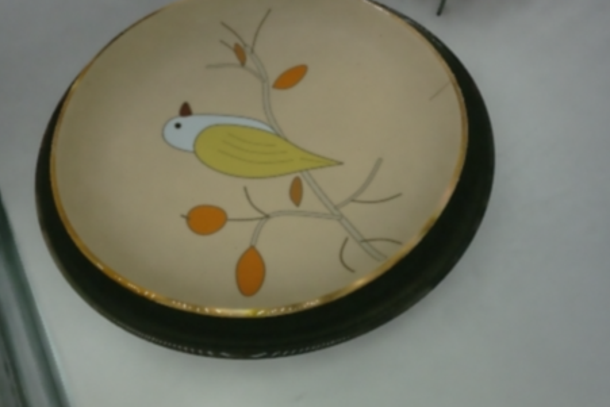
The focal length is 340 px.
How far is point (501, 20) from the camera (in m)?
0.235
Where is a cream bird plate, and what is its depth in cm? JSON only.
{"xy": [265, 146], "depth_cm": 18.6}
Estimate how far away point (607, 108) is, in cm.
20.0
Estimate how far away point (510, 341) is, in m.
0.154
